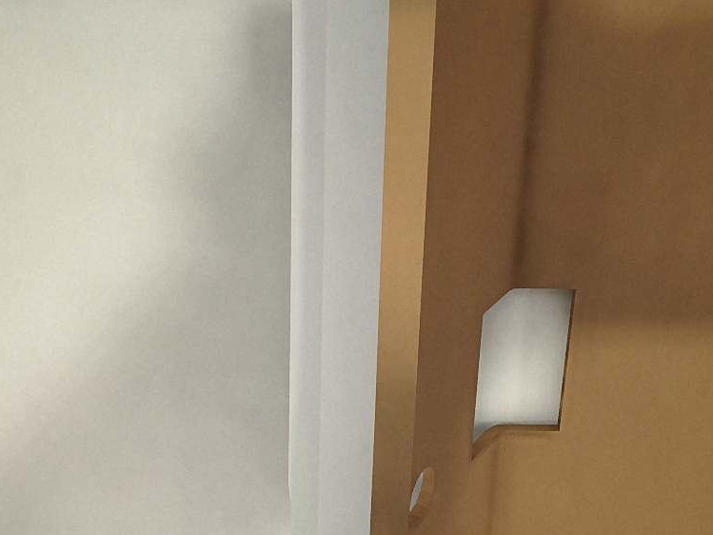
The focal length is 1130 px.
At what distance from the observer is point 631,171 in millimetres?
240

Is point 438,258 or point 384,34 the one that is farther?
point 438,258

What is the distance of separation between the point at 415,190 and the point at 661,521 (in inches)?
8.98

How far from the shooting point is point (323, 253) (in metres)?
0.116

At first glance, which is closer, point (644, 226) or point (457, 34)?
point (457, 34)

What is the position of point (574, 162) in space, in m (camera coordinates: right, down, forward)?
(0.046, -0.022, 0.239)

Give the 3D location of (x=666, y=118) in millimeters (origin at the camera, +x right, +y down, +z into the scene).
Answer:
(65, -31, 235)

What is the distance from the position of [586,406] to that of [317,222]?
0.517ft

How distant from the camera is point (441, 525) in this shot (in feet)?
0.812

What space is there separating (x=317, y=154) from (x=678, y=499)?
0.188 metres

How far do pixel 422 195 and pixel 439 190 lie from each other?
13.4cm

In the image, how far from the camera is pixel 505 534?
27.9 cm

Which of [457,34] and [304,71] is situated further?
[457,34]

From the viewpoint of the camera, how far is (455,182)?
0.211 metres

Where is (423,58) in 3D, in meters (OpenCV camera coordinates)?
(0.004, -0.013, 0.068)

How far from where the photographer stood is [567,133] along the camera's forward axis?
0.236 m

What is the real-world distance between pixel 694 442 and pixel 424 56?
0.221 metres

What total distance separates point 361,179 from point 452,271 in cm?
13.8

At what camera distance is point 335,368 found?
10.6 centimetres

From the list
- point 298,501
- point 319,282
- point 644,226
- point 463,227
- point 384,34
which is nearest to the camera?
point 384,34

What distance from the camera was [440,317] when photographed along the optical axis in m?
0.220

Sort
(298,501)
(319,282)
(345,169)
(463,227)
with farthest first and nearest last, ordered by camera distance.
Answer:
(463,227) > (298,501) > (319,282) > (345,169)

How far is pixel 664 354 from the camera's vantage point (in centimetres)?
25.8
